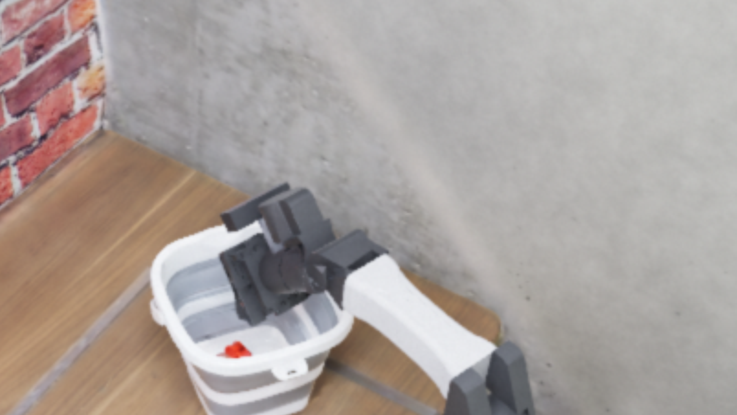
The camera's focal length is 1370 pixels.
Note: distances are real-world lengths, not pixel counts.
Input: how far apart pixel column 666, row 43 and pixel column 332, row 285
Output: About 0.50 m, straight-line.
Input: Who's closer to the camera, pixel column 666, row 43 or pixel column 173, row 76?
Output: Should be pixel column 666, row 43.
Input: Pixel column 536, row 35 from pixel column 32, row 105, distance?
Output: My estimate is 0.79 m.
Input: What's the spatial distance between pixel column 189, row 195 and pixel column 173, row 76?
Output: Roughly 0.19 m.
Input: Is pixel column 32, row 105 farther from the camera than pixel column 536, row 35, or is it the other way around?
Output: Pixel column 32, row 105 sits farther back.
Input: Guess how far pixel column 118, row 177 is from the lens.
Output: Depth: 2.19 m.
